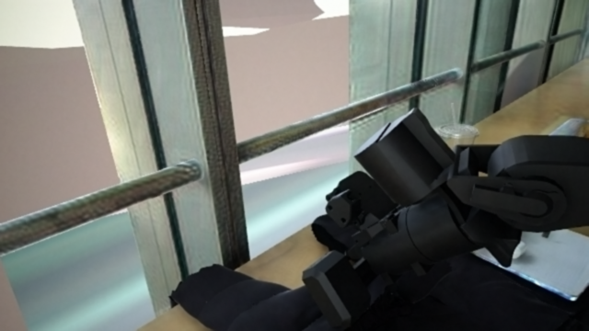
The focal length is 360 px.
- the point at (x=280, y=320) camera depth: 411 mm.
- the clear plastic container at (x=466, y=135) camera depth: 839 mm.
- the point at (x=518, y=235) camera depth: 287 mm.
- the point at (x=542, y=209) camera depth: 244 mm.
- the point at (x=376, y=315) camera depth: 391 mm.
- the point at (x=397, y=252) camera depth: 338 mm.
